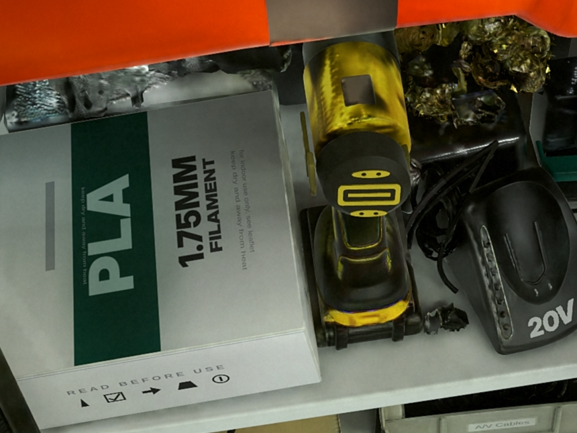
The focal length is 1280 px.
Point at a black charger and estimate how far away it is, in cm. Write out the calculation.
Position in the image: (501, 229)
Edges: (483, 185), (560, 339)
Apparent size = sqrt((560 - 483)^2 + (339 - 185)^2) = 172 px
Physical size: about 11.7 cm
Depth = focal length * physical size / apparent size = 1280 * 11.7 / 172 = 87.1 cm
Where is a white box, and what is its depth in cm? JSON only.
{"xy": [216, 301], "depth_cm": 79.7}
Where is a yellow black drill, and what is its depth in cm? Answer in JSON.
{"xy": [349, 88], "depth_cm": 71.2}
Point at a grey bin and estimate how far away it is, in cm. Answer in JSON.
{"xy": [409, 429], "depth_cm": 110.2}
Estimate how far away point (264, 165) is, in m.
0.86
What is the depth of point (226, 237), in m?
0.82
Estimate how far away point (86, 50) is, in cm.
41.6
